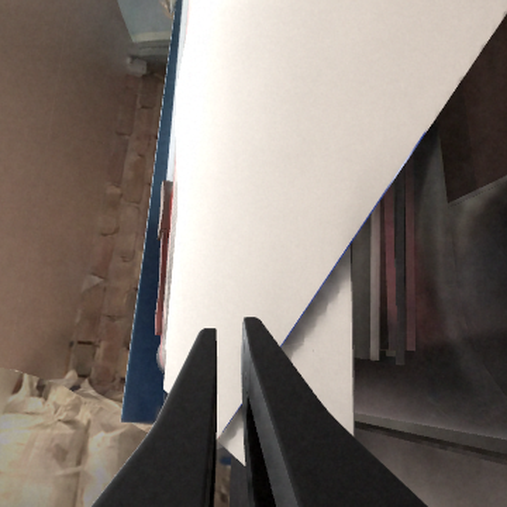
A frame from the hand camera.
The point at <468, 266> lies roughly 65 millimeters from the fingertips.
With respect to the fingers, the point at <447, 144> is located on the right.
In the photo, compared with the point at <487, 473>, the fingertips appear higher.
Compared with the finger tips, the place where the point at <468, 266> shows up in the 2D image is higher.
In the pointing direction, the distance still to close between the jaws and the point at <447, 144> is 154 millimeters.
